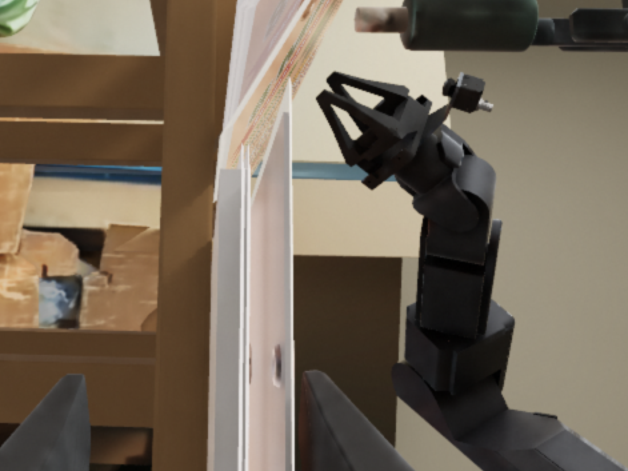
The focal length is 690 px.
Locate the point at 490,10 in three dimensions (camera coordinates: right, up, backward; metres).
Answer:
(0.111, 0.145, -0.454)

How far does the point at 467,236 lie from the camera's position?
2.448ft

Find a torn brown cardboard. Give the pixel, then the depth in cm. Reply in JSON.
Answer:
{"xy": [120, 271], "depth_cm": 151.9}

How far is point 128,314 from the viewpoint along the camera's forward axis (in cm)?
156.2

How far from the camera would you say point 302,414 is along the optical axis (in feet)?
0.36

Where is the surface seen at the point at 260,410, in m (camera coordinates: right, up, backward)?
(-0.012, -0.036, -0.147)

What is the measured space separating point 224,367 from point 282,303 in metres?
0.03

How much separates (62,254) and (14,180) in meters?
0.19

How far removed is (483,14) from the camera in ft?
1.49

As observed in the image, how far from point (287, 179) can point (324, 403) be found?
34 millimetres

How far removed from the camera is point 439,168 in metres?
0.71

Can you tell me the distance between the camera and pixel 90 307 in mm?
1479

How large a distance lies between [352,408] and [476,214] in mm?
636

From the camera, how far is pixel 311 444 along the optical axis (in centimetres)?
10.3

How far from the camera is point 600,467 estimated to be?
2.515 feet
